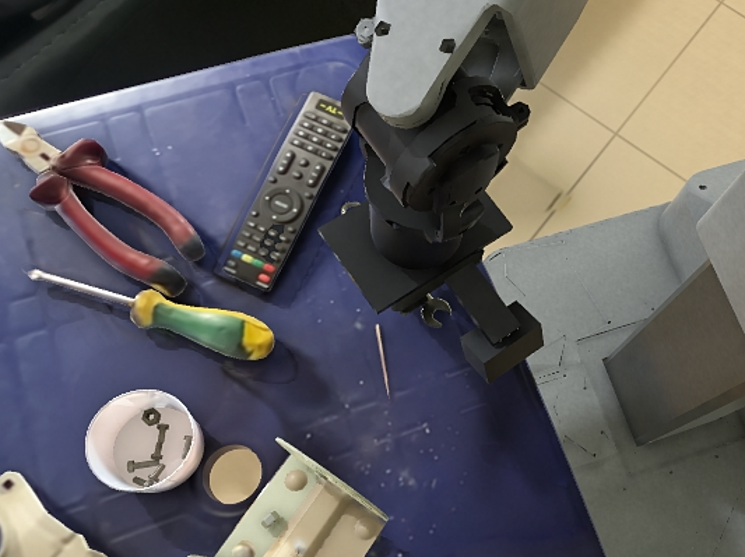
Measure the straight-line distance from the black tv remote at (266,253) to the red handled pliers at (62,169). about 17 centimeters
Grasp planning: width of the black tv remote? about 4 centimeters
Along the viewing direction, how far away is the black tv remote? about 56 centimeters
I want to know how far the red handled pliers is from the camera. about 56 centimeters
